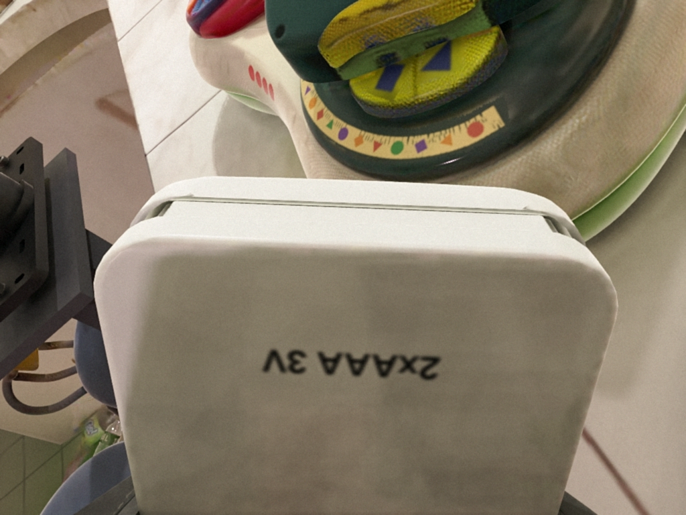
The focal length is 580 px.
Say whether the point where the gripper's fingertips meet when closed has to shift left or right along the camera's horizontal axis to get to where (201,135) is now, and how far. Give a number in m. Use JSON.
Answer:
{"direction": "left", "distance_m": 0.115}

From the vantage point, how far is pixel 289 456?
69mm

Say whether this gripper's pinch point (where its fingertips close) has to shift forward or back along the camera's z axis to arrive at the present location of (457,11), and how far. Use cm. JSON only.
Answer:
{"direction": "forward", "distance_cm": 9.9}

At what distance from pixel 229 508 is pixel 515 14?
18.2 centimetres

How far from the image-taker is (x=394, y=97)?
0.219m

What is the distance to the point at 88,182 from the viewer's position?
1559mm

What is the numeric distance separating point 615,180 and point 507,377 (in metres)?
0.170

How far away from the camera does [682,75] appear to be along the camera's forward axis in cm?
20.4

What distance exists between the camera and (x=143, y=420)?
0.219 feet

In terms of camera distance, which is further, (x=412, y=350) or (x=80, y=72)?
(x=80, y=72)

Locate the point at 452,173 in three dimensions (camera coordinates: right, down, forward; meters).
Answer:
(0.041, -0.032, 0.218)

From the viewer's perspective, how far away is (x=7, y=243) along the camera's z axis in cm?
45.1

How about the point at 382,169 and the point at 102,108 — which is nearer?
the point at 382,169

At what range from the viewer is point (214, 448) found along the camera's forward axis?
0.068m

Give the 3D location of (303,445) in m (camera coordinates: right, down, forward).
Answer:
(-0.005, 0.022, 0.068)

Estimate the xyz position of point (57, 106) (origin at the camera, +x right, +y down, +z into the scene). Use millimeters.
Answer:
(-689, -364, 1402)

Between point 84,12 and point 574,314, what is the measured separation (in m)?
1.133

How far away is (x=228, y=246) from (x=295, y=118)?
0.780 ft

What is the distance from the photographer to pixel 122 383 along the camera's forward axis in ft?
0.211

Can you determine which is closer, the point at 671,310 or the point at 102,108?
the point at 671,310

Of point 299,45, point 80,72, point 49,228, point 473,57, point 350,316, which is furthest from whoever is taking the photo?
point 80,72

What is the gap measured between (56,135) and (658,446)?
1537 mm

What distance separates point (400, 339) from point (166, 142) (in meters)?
0.479

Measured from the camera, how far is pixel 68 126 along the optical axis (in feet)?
4.731

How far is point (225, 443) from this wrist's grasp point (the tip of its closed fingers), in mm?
34

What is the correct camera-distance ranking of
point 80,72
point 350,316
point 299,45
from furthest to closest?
point 80,72 → point 299,45 → point 350,316

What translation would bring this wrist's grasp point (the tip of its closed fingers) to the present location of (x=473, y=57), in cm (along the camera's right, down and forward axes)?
(4.6, -11.0, 11.2)
